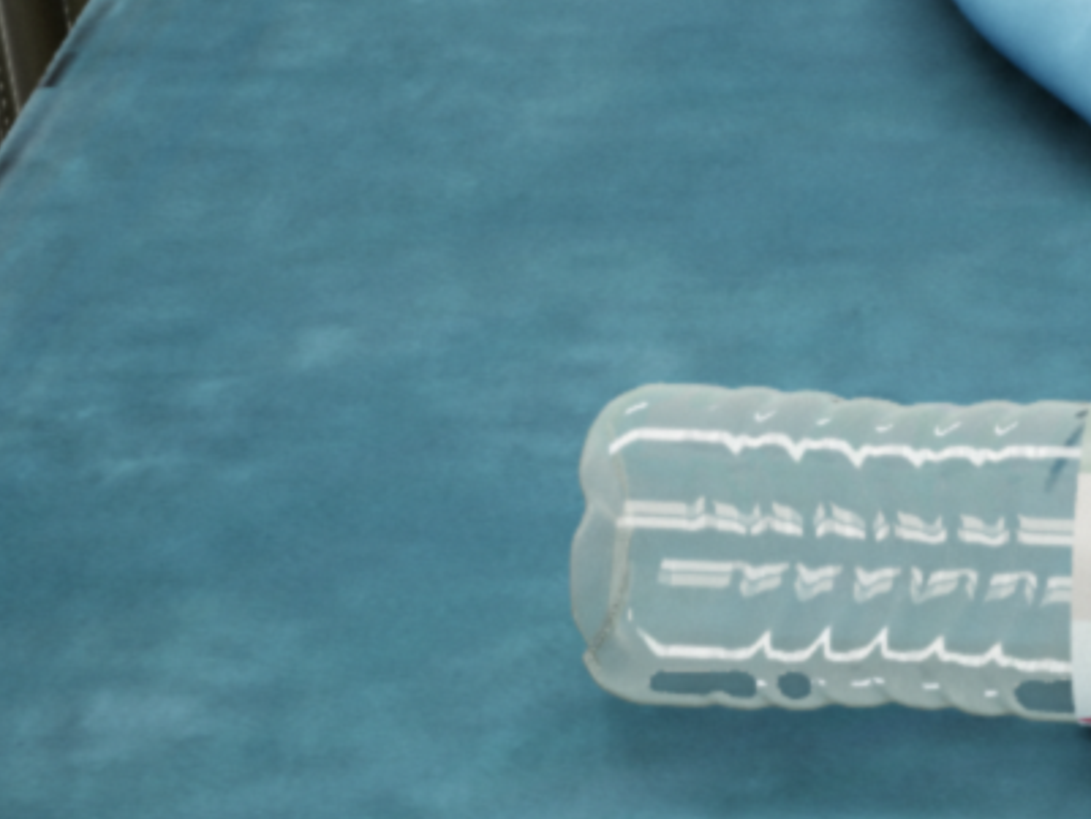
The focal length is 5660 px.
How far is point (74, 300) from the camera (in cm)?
132.7
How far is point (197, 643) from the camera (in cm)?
117.9
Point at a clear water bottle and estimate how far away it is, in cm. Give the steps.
Pixel: (774, 605)
Edge pixels: (1065, 720), (1078, 403)
Apparent size = √((1078 − 1065)² + (720 − 403)²) = 317 px
Physical size ≈ 6.3 cm
Distance from the camera = focal length × physical size ÷ apparent size = 5660 × 6.3 ÷ 317 = 112.5 cm
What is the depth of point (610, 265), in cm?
133.7
